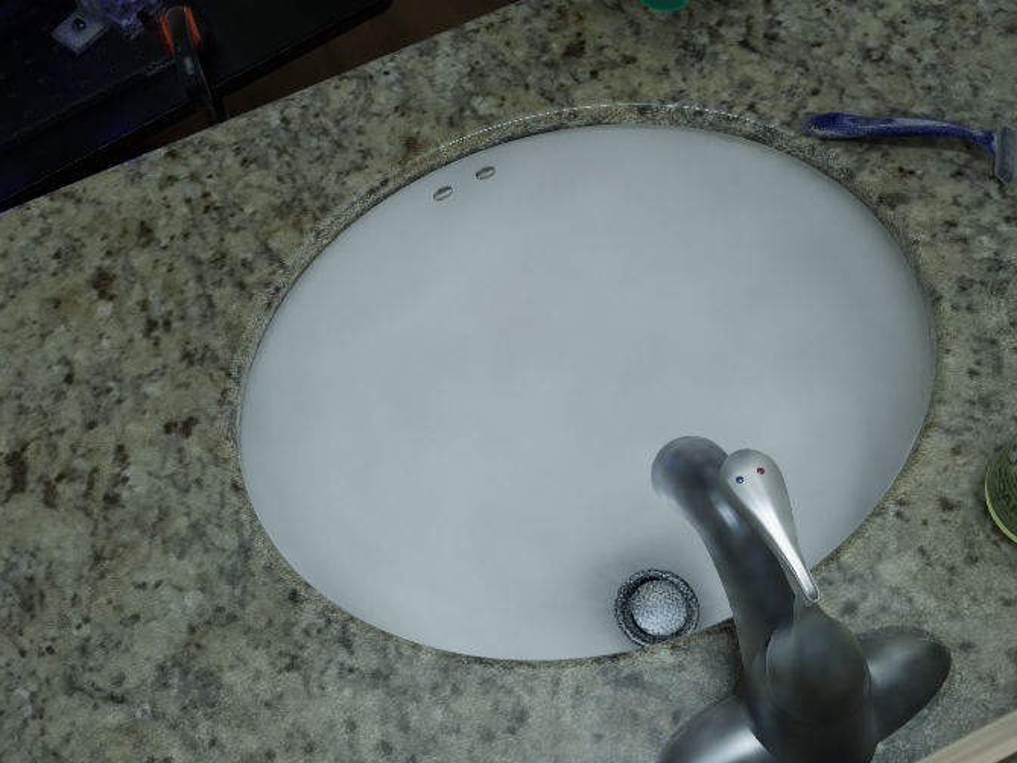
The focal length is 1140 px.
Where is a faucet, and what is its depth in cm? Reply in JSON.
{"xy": [748, 479], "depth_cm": 49.9}
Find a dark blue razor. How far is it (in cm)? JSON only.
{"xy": [990, 140], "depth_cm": 68.9}
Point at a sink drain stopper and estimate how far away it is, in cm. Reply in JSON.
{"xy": [668, 617], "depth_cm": 75.1}
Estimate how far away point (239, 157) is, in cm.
75.4
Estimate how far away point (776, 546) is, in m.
0.490
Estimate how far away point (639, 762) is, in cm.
57.2
